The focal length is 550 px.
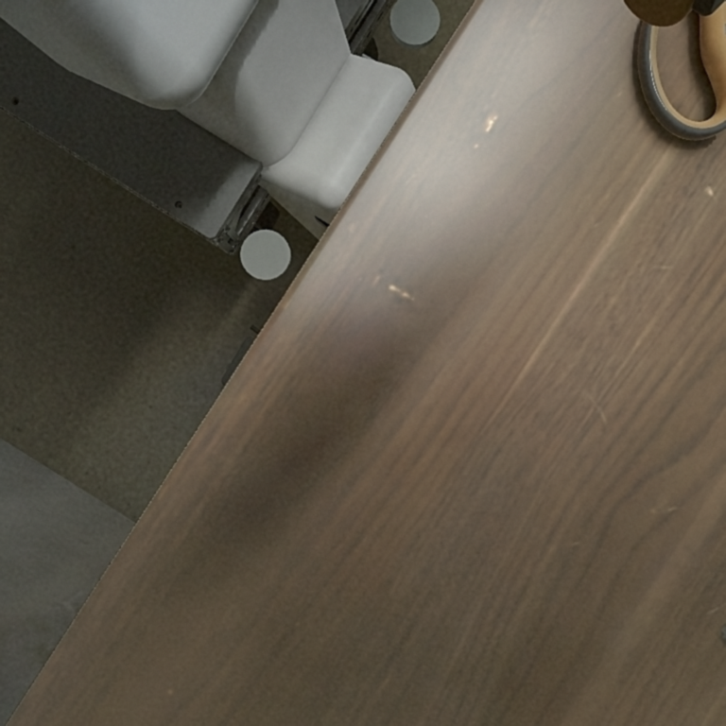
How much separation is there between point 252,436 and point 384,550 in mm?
79

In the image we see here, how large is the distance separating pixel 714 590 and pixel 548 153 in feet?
0.708

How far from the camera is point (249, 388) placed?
0.809 feet

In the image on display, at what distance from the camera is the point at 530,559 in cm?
25.3

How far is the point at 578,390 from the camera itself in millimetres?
251

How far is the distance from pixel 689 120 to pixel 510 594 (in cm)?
22.5

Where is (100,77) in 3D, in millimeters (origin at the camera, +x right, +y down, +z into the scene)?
(-227, -247, 475)

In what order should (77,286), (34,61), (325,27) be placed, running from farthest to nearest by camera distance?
(77,286)
(34,61)
(325,27)

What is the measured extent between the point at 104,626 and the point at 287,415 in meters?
0.126

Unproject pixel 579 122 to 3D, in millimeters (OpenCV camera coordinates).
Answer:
(97, -108, 248)

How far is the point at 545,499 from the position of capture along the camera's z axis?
0.252 meters

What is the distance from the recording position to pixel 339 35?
0.657 metres

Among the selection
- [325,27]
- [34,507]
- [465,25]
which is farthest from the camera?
[34,507]

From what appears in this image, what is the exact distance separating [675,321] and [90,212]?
44.05 inches

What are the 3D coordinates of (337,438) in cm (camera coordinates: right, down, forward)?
(-1.1, 3.4, 24.8)

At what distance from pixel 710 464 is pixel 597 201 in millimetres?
132

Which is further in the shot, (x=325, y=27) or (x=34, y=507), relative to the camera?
(x=34, y=507)

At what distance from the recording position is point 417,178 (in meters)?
0.246

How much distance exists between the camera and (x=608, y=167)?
9.79 inches

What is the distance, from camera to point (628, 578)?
255 millimetres

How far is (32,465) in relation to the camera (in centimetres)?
107.6

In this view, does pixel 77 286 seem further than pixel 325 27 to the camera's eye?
Yes

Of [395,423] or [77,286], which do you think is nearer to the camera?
[395,423]
